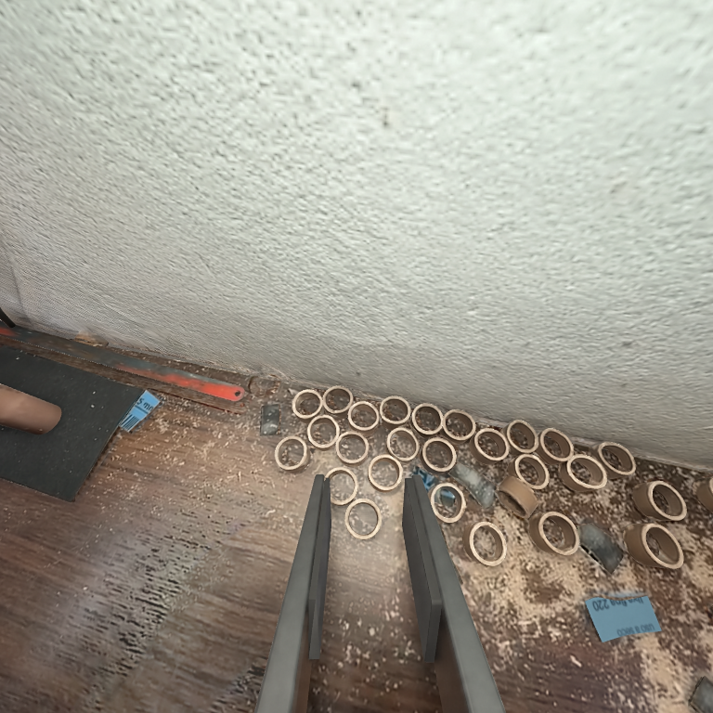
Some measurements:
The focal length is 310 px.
### Tell me whether the jaws would still fall short of the hacksaw blade near (157,373) once pushed 20 cm along their axis.
no

### What move in the plane at right angles to the fingers makes the tool tip face the hacksaw blade near (157,373) head-on?
15.2 cm to the left and 2.3 cm up

### The surface at (22,499) — left of the gripper or not?
yes

### Before approaching the beige ring near (351,506), how far must I move horizontally and vertically to be lined up?
0.8 cm to the left and 2.9 cm down

### which way to nudge the arm for the surface at (136,433), left or right
left

### gripper-frame offset to the surface at (357,527)?
0.4 cm to the left, 4.4 cm down and 2.5 cm forward

